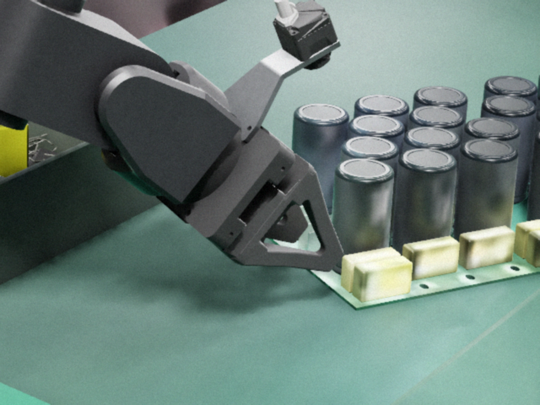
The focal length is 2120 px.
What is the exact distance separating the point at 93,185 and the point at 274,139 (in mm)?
186

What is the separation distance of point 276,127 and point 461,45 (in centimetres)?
24.7

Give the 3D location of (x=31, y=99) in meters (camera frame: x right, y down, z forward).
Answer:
(-0.121, -0.052, 1.081)

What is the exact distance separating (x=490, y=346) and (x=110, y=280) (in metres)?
0.229

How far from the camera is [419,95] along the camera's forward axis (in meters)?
1.378

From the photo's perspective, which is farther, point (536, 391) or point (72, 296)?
point (72, 296)

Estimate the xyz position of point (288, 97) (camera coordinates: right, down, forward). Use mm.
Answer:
(14, -77, 1556)

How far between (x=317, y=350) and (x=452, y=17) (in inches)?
24.38

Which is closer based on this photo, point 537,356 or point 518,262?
point 537,356

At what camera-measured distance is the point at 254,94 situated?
46.20 inches

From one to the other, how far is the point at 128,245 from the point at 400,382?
0.745ft

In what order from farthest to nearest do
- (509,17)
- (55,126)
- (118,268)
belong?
(509,17), (118,268), (55,126)

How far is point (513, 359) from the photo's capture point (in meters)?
1.189

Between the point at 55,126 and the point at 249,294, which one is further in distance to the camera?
the point at 249,294

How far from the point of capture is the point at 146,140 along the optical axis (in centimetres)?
111.2

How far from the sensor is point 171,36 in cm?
166.8

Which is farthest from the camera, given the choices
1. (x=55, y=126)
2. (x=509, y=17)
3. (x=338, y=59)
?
(x=509, y=17)

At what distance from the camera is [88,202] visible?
129.4cm

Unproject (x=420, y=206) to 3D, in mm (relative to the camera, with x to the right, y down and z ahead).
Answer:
(90, 2, 1274)

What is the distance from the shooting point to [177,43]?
5.428 feet

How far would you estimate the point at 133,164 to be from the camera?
1.115 metres

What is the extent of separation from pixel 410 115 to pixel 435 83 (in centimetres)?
25.6

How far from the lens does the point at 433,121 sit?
133.7 cm
